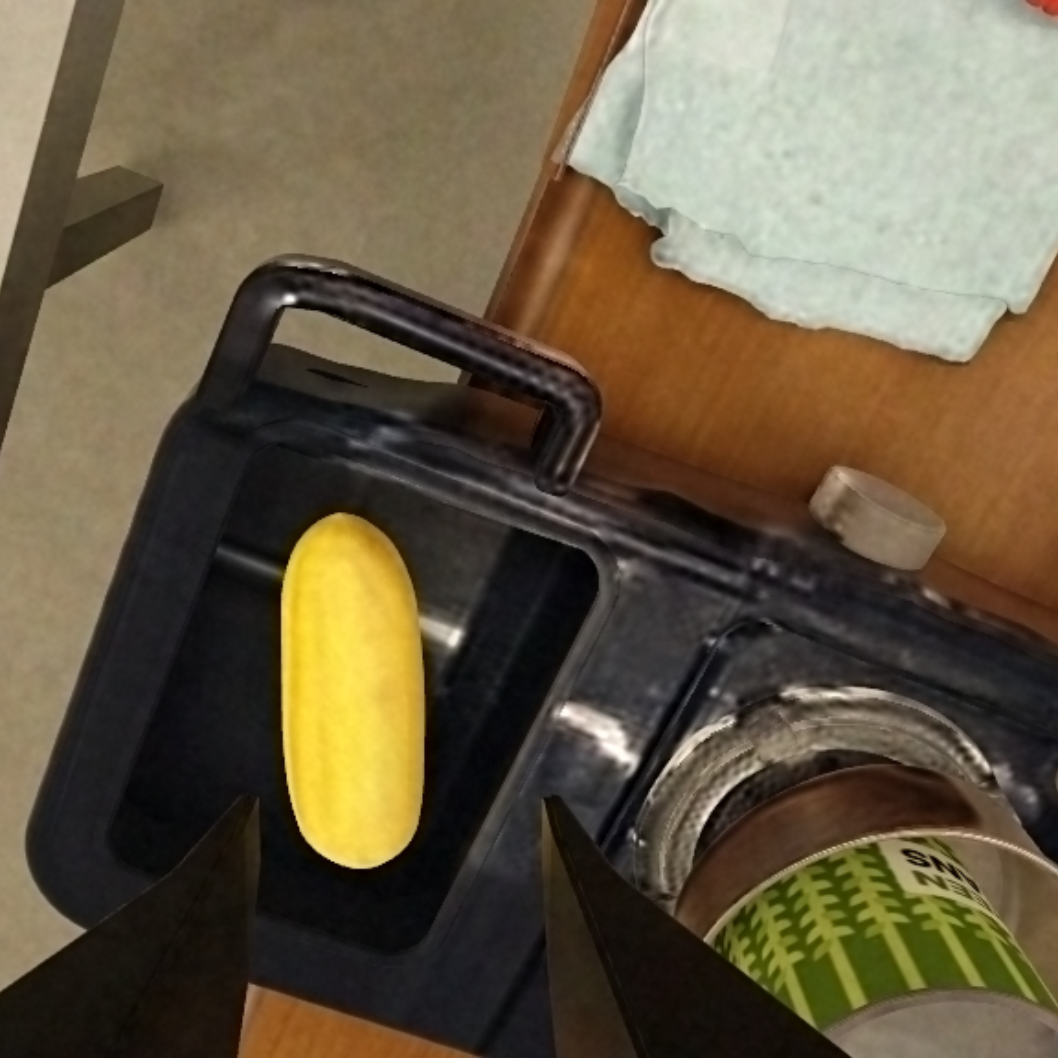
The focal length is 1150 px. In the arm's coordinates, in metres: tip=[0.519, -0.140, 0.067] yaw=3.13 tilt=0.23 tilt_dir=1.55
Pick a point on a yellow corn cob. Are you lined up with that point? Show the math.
Yellow corn cob: pixel (360, 592)
Going straight down, the gripper lands at: (413, 602)
Error right in the picture ≈ -0.011 m
Error up in the picture ≈ 0.007 m
Picture right, in the arm's axes = (cos(yaw), sin(yaw)) = (cos(3.13), sin(3.13)) = (-1.000, 0.012)
Picture up, in the arm's axes = (-sin(yaw), cos(yaw)) = (-0.012, -1.000)
Move = error right × picture right + error up × picture up = -0.011 × (-1.000, 0.012) + 0.007 × (-0.012, -1.000) = (0.011, -0.007) m
Target = tip + move = (0.519, -0.140) + (0.011, -0.007) = (0.530, -0.147) m
Length of the move = √(0.011² + (-0.007)²) = 0.013 m
Lined up (within 0.02 m)? 0.013 < 0.02, so yes
